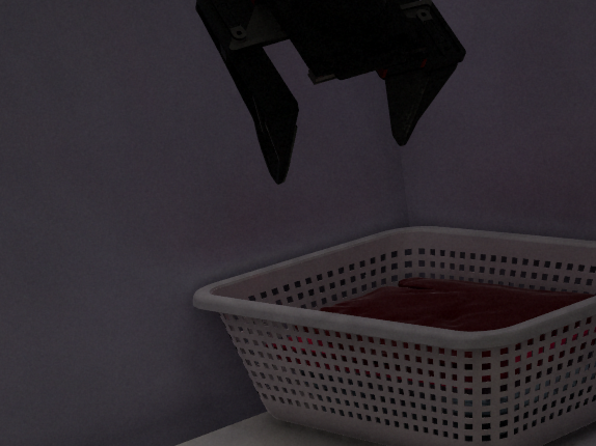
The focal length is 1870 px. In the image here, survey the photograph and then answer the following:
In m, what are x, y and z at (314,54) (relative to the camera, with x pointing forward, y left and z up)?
(1.115, -0.010, 0.101)

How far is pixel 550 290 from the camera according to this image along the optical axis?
151.5cm

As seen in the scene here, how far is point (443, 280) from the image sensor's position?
1597mm

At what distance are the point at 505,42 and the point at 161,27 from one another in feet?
0.929

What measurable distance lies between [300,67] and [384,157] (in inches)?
4.92

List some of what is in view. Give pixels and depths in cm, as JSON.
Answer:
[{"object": "white basket", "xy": [292, 400], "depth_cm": 147.9}]

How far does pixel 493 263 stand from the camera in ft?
5.175

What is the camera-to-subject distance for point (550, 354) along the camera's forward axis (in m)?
1.323

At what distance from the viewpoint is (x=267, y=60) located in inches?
44.72

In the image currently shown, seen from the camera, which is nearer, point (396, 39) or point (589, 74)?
point (396, 39)

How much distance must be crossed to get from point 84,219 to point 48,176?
0.047 m

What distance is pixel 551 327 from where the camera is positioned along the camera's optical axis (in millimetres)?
1283

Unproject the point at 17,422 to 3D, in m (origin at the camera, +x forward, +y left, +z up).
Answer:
(1.432, 0.215, -0.153)

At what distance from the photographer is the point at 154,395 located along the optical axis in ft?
4.962

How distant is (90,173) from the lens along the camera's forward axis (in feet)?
4.790

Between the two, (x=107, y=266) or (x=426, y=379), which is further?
(x=107, y=266)

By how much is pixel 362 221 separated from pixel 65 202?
0.308m
